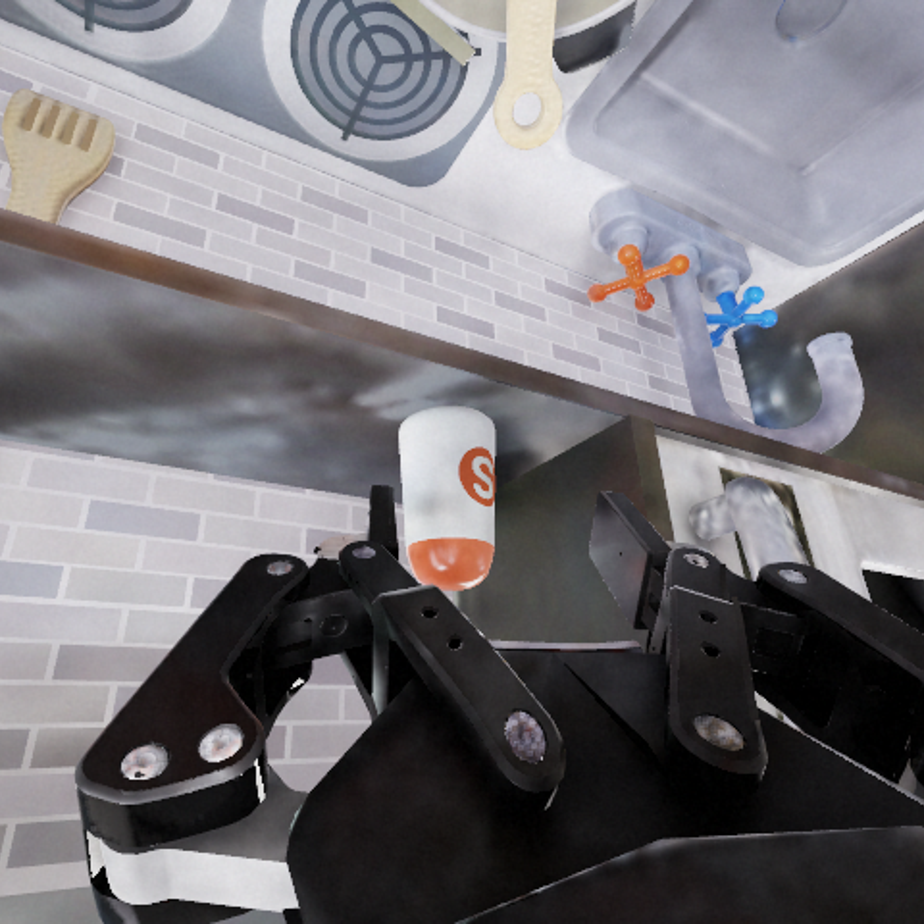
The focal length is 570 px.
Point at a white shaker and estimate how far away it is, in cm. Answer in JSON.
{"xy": [464, 482], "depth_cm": 18.5}
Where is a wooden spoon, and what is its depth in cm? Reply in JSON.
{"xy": [532, 35], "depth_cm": 21.7}
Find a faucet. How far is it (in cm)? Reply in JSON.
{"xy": [707, 378], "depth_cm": 34.5}
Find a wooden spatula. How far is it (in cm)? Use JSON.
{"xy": [81, 141], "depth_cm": 27.7}
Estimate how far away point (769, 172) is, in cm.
41.4
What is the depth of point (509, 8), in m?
0.214
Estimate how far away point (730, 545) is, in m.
0.213
